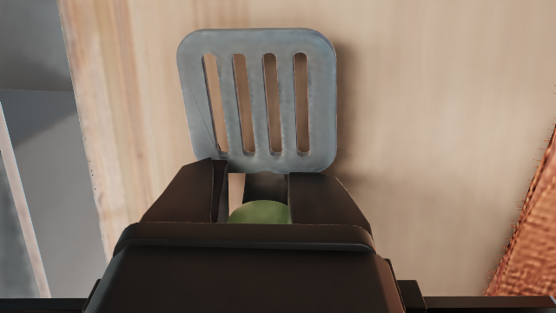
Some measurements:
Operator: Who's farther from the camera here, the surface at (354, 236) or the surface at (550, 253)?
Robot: It's the surface at (550, 253).
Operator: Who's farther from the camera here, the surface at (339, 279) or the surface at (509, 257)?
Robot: It's the surface at (509, 257).
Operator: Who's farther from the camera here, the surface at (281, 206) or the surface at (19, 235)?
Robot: It's the surface at (19, 235).
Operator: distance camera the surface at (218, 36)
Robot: About 103 mm.
